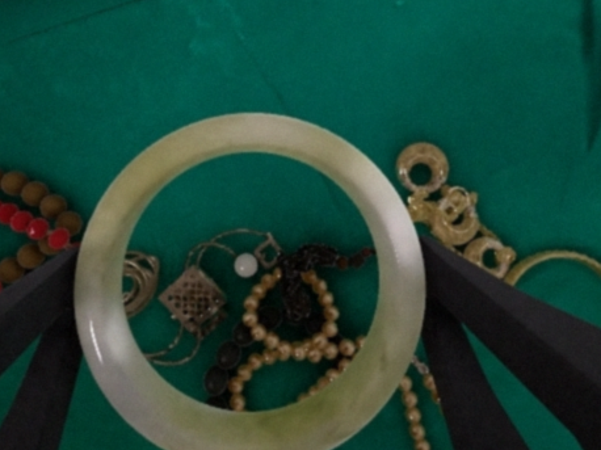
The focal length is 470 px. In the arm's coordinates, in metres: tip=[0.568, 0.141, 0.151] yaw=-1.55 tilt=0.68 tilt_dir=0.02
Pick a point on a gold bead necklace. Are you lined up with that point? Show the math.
Gold bead necklace: at (257, 291)
Going straight down, the gripper lands at: (255, 245)
Offset right in the image ≈ 0.001 m
Offset up in the image ≈ -0.022 m
Image right, in the arm's axes = (cos(yaw), sin(yaw)) = (cos(-1.55), sin(-1.55)) = (0.021, -1.000)
Image up, in the arm's axes = (-sin(yaw), cos(yaw)) = (1.000, 0.021)
Move = offset right * image right + offset up * image up = 0.001 * (0.021, -1.000) + (-0.022) * (1.000, 0.021) = (-0.022, -0.001) m
Goal = tip + move = (0.568, 0.141) + (-0.022, -0.001) = (0.546, 0.140) m
Length of the move = sqrt((-0.022)^2 + (-0.001)^2) = 0.022 m
Lined up (within 0.02 m)? 0.022 >= 0.02, so no
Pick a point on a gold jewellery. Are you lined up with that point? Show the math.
Gold jewellery: at (440, 215)
Going straight down, the gripper lands at: (255, 245)
Offset right in the image ≈ 0.093 m
Offset up in the image ≈ 0.011 m
Image right, in the arm's axes = (cos(yaw), sin(yaw)) = (cos(-1.55), sin(-1.55)) = (0.021, -1.000)
Image up, in the arm's axes = (-sin(yaw), cos(yaw)) = (1.000, 0.021)
Move = offset right * image right + offset up * image up = 0.093 * (0.021, -1.000) + 0.011 * (1.000, 0.021) = (0.013, -0.093) m
Goal = tip + move = (0.568, 0.141) + (0.013, -0.093) = (0.581, 0.048) m
Length of the move = sqrt(0.013^2 + (-0.093)^2) = 0.094 m
Lined up (within 0.02 m)? 0.094 >= 0.02, so no
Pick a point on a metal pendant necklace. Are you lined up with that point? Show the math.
Metal pendant necklace: at (190, 324)
Going straight down, the gripper lands at: (255, 245)
Offset right in the image ≈ -0.032 m
Offset up in the image ≈ -0.036 m
Image right, in the arm's axes = (cos(yaw), sin(yaw)) = (cos(-1.55), sin(-1.55)) = (0.021, -1.000)
Image up, in the arm's axes = (-sin(yaw), cos(yaw)) = (1.000, 0.021)
Move = offset right * image right + offset up * image up = -0.032 * (0.021, -1.000) + (-0.036) * (1.000, 0.021) = (-0.037, 0.031) m
Goal = tip + move = (0.568, 0.141) + (-0.037, 0.031) = (0.531, 0.172) m
Length of the move = sqrt((-0.037)^2 + 0.031^2) = 0.048 m
Lined up (within 0.02 m)? 0.048 >= 0.02, so no
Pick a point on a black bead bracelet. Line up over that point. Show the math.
Black bead bracelet: at (215, 385)
Going straight down, the gripper lands at: (255, 245)
Offset right in the image ≈ -0.020 m
Offset up in the image ≈ -0.064 m
Image right, in the arm's axes = (cos(yaw), sin(yaw)) = (cos(-1.55), sin(-1.55)) = (0.021, -1.000)
Image up, in the arm's axes = (-sin(yaw), cos(yaw)) = (1.000, 0.021)
Move = offset right * image right + offset up * image up = -0.020 * (0.021, -1.000) + (-0.064) * (1.000, 0.021) = (-0.064, 0.019) m
Goal = tip + move = (0.568, 0.141) + (-0.064, 0.019) = (0.504, 0.160) m
Length of the move = sqrt((-0.064)^2 + 0.019^2) = 0.067 m
Already lined up (within 0.02 m)? 0.067 >= 0.02, so no
